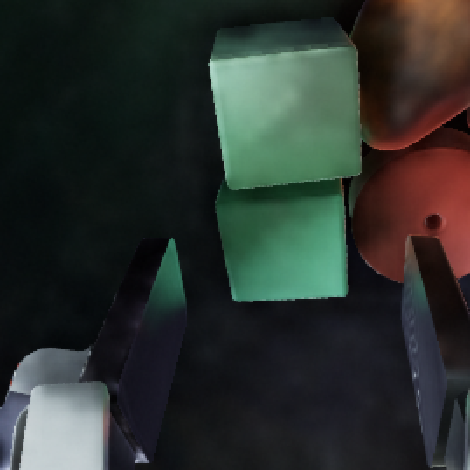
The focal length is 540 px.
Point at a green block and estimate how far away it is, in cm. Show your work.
Position in the image: (299, 91)
Edges: (216, 110), (359, 94)
Apparent size = sqrt((359 - 216)^2 + (110 - 94)^2) = 144 px
True size: about 2.5 cm
Depth = focal length * true size / apparent size = 540 * 2.5 / 144 = 9.4 cm
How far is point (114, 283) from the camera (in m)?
0.126
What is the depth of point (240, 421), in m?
0.135
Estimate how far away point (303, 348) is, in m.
0.148
